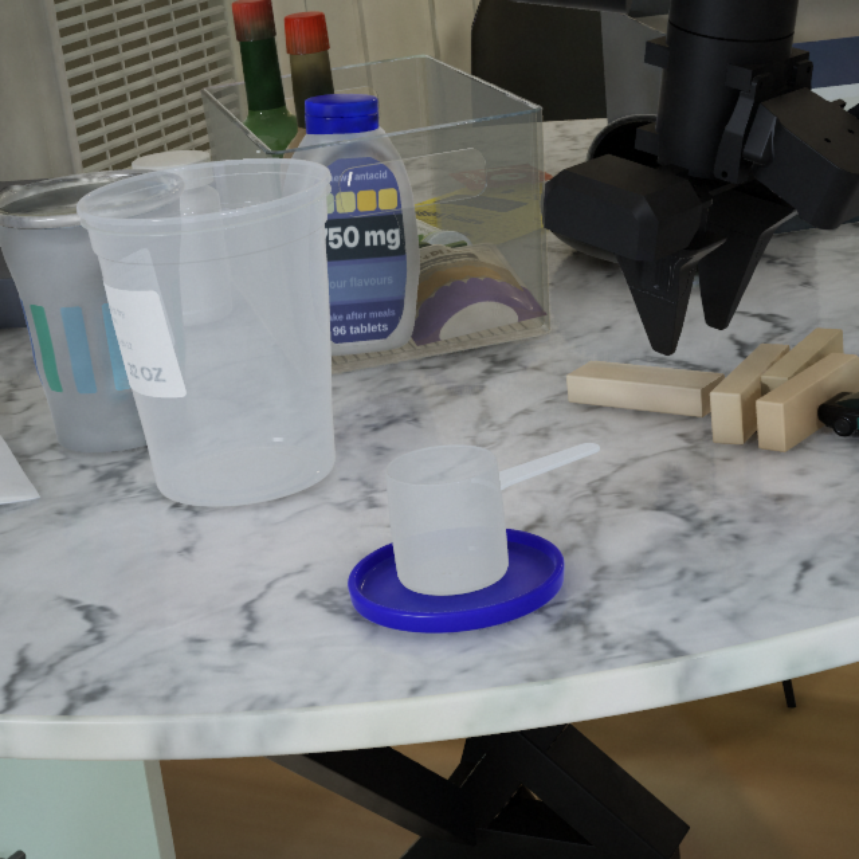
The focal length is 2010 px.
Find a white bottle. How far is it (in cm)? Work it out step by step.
Pixel: (360, 196)
Edges: (341, 194), (410, 182)
Span in pixels = √((410 - 341)² + (194 - 182)²) = 70 px
True span ≈ 3.9 cm
Depth = focal length × true span / span in pixels = 2010 × 3.9 / 70 = 112.0 cm
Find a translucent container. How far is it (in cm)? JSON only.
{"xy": [204, 231], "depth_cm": 85.2}
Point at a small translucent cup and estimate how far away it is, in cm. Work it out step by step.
Pixel: (454, 538)
Edges: (492, 452), (493, 583)
Span in pixels = √((493 - 492)² + (583 - 452)²) = 131 px
True span ≈ 5.2 cm
Depth = focal length × true span / span in pixels = 2010 × 5.2 / 131 = 79.8 cm
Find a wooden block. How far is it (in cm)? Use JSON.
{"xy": [643, 385], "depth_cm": 96.8}
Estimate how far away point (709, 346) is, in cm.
105.9
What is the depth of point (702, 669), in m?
0.722
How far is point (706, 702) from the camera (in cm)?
221.9
